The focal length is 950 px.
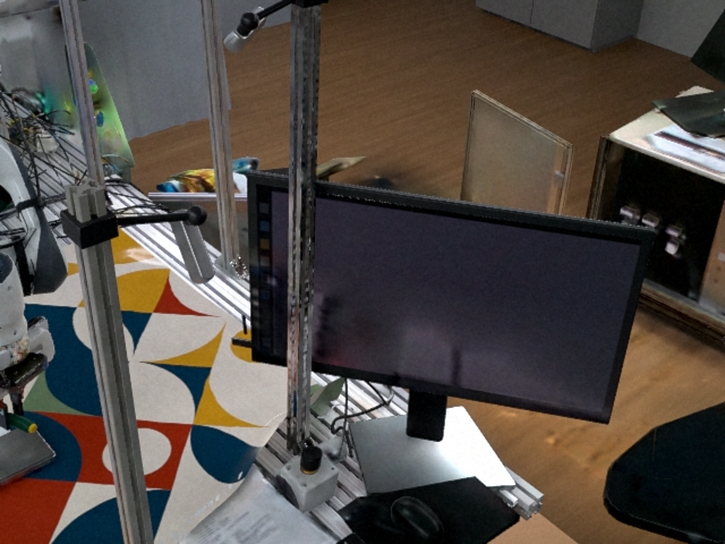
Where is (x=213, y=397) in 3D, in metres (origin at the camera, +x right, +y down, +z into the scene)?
(-0.287, 0.242, 1.832)

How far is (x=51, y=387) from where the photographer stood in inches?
72.53

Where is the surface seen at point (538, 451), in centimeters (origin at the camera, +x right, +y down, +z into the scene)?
(51.6, 52.6, 277.9)

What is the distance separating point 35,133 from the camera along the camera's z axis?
2.754m

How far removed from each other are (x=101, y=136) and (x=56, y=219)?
1.032 metres

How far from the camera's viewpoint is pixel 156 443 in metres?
1.724

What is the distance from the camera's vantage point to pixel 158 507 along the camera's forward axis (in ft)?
5.251

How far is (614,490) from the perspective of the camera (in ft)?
6.792

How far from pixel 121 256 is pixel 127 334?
0.301 metres

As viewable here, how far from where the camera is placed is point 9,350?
1517 millimetres

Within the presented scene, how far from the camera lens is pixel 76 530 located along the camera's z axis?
61.06 inches

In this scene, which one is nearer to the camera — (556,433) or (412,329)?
(412,329)

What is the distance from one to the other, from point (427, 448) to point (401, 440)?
5.0cm

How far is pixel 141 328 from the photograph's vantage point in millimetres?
2005

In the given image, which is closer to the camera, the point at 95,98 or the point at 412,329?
the point at 412,329

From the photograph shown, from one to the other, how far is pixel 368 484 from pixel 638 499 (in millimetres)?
724

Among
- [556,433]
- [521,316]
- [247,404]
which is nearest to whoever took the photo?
[521,316]
